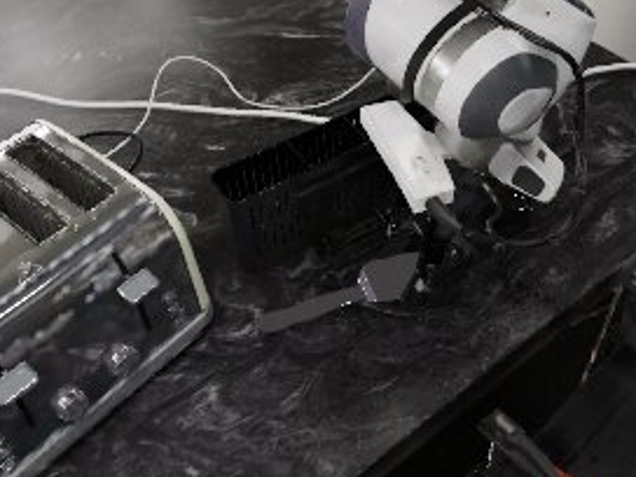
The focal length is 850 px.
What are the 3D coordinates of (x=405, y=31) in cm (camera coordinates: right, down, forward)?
(7.1, -16.7, 66.5)

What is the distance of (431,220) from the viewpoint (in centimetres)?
83.2

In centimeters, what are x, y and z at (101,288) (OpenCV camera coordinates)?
(-18.3, 4.0, 76.7)

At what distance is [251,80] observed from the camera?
1.186 metres

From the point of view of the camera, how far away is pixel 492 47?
0.636m

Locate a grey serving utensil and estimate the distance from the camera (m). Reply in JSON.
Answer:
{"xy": [384, 286], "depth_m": 0.893}

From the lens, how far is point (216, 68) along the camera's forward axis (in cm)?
117.9

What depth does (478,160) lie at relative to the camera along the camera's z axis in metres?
0.762

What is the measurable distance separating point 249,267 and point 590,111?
0.498m

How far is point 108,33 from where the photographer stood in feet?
4.243

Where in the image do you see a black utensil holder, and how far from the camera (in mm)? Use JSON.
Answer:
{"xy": [312, 209], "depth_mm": 925}

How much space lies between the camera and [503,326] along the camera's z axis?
86.8 cm

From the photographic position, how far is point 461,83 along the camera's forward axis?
64.0 cm

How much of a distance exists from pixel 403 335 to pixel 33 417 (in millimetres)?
344

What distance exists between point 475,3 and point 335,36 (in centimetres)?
61.2
